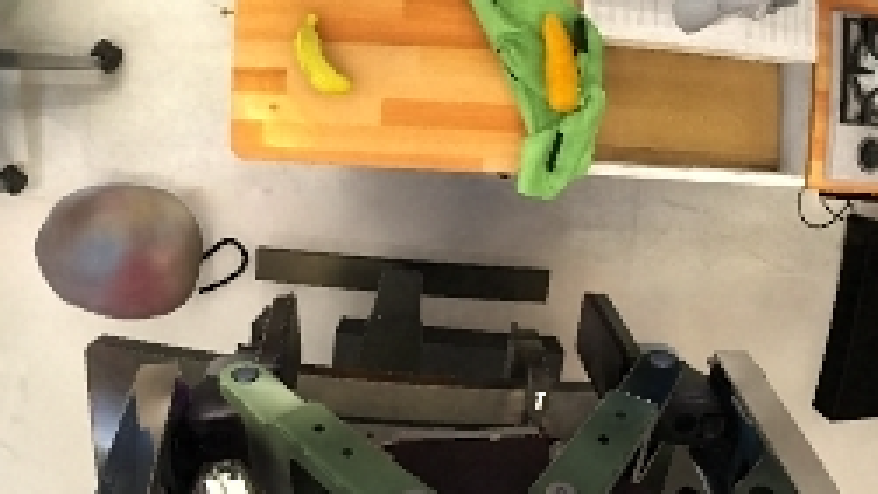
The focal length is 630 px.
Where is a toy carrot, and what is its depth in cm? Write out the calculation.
Pixel: (557, 40)
Endpoints: (558, 17), (563, 111)
Span in the image = sqrt((563 - 558)^2 + (111 - 17)^2) = 94 px
Physical span ≈ 10.1 cm
Distance from the camera = focal length * physical span / span in the image = 630 * 10.1 / 94 = 67.7 cm
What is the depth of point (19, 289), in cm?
137.9
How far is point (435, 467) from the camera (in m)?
0.112
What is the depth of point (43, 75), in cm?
132.3
